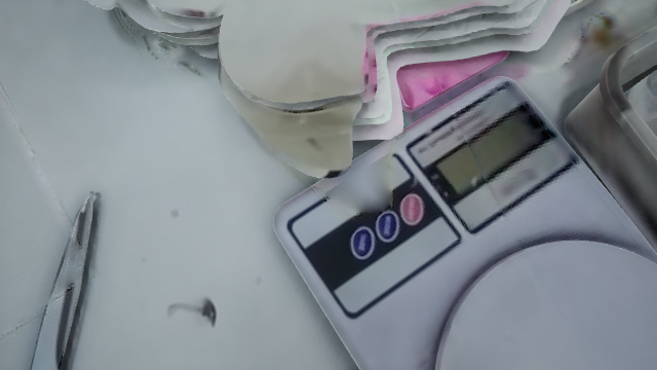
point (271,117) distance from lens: 23.4 cm
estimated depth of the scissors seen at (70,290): 24.7 cm
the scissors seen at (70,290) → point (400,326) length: 16.1 cm
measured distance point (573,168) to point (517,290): 7.3 cm
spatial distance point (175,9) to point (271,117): 6.5 cm
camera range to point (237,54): 24.3 cm
